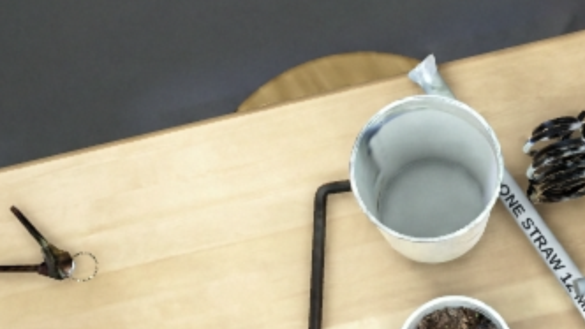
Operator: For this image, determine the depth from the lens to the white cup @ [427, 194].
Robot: about 35.1 in
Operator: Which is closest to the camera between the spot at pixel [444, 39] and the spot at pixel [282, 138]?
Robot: the spot at pixel [282, 138]
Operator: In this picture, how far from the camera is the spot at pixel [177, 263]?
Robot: about 35.8 in
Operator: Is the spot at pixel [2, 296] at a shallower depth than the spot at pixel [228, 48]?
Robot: yes
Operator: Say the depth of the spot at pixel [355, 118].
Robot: about 36.2 in
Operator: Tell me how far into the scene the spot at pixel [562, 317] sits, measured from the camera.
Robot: about 33.7 in
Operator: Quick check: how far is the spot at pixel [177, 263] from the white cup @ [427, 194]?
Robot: about 7.5 in
